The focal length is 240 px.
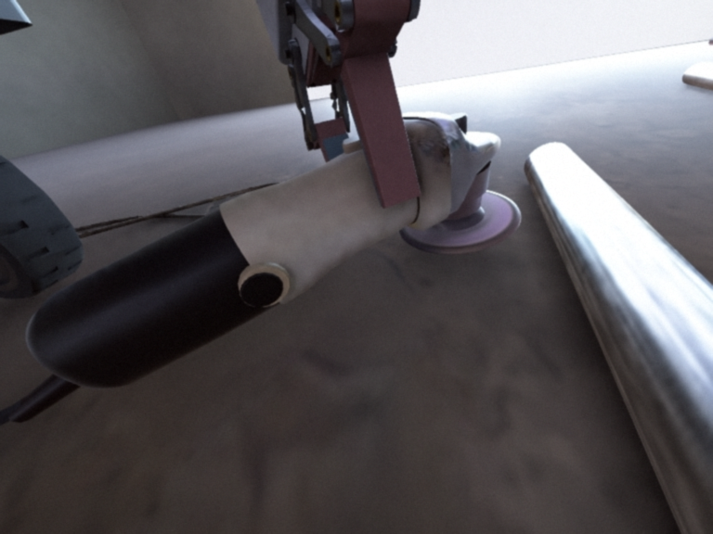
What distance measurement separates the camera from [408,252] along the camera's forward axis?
21.8cm

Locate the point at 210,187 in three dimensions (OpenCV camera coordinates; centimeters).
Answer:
(-28.7, -15.6, 46.6)

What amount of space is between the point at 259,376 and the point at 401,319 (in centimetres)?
9.6

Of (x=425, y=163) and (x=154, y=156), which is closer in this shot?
(x=425, y=163)

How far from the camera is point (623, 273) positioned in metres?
0.12

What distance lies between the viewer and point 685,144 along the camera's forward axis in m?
0.33

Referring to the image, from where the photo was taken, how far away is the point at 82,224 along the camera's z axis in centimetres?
39.5

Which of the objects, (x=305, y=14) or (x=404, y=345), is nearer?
(x=305, y=14)

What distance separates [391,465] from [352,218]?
114mm

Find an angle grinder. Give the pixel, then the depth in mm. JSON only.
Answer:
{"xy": [331, 211], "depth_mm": 118}

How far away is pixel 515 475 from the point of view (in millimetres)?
95

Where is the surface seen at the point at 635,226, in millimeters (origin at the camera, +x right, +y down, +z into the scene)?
(159, -23, 135)

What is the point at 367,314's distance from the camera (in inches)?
6.62

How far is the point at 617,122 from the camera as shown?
44.5 centimetres

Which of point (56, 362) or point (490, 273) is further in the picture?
point (490, 273)

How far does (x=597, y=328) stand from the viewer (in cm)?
11.8

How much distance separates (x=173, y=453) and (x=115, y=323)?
73mm

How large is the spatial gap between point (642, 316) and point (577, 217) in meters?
0.09
